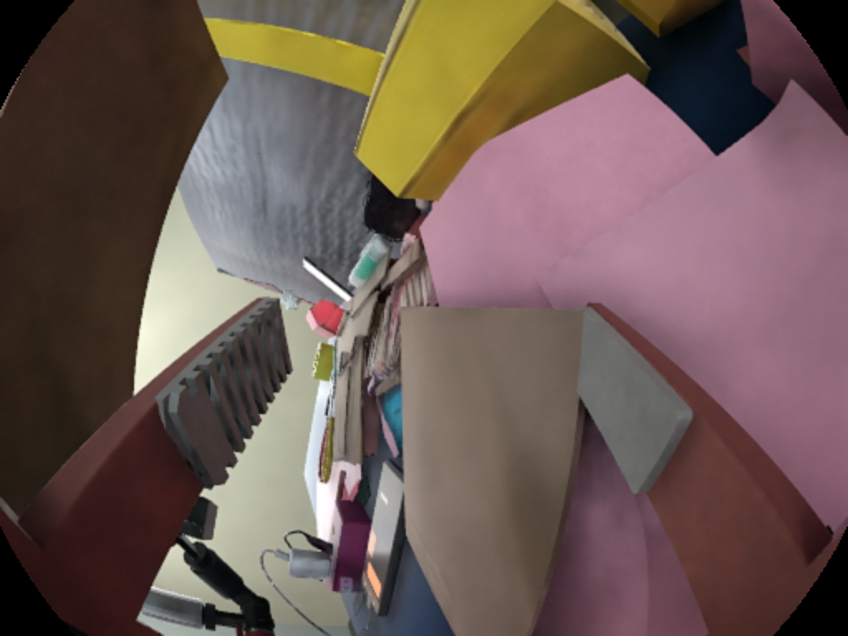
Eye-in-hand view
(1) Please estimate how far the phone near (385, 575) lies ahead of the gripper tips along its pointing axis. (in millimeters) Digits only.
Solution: 49
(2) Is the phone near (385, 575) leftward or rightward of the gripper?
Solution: left
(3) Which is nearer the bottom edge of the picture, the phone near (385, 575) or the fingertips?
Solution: the phone near (385, 575)
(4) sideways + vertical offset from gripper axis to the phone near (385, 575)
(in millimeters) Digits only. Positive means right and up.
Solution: -38, -277
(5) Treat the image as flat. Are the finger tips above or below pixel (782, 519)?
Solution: above
